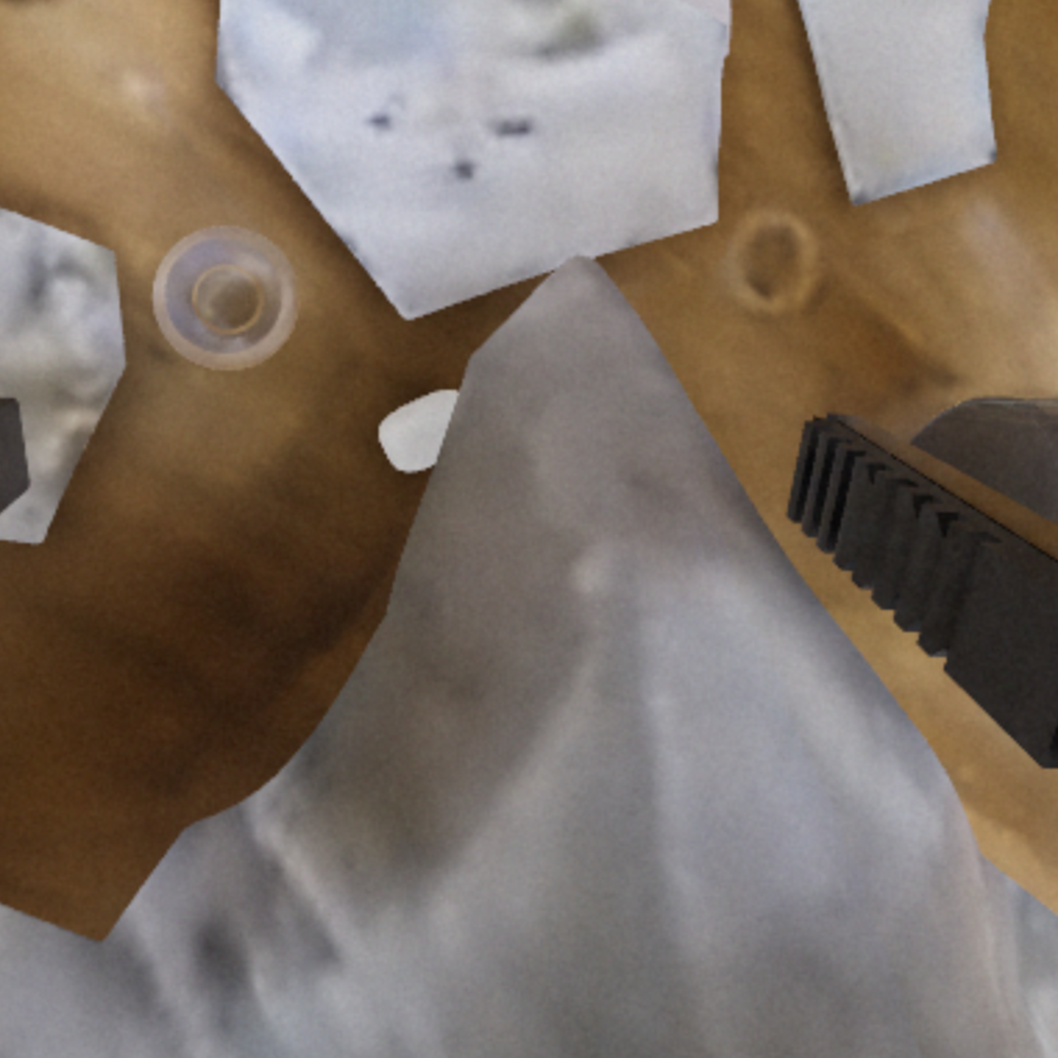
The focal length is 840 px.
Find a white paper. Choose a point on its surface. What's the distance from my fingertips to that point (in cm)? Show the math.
Where the fingertips would meet: at (413, 453), depth ≈ 10.0 cm
White paper: at (424, 57), depth ≈ 15.5 cm
Ahead = object depth - fingertip depth = 15.5 - 10.0 = 5.5 cm
Right of the fingertips ≈ 0.2 cm
Down from the fingertips ≈ -7.3 cm
Distance = sqrt(ahead^2 + right^2 + down^2) = sqrt(5.5^2 + 0.2^2 + (-7.3)^2) = 9.1 cm
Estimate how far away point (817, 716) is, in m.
0.102
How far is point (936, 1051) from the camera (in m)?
0.086
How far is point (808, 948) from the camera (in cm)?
8.6
